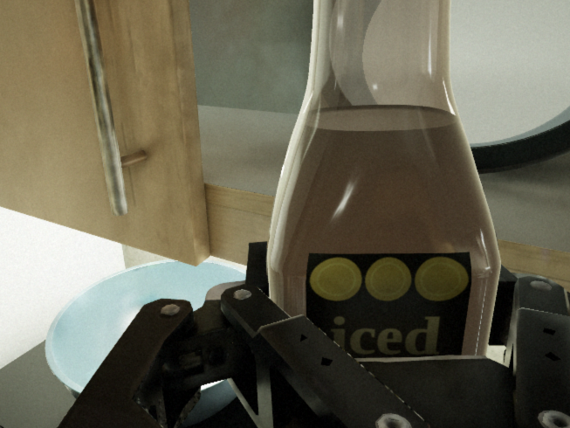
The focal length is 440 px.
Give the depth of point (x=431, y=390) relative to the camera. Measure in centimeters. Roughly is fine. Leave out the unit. 9
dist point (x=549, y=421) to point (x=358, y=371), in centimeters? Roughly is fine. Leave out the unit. 3
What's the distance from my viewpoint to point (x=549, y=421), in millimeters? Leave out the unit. 70
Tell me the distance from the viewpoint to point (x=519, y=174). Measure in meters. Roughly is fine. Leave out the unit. 0.36
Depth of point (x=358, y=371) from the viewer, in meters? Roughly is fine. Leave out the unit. 0.08
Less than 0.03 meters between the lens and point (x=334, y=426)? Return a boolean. False
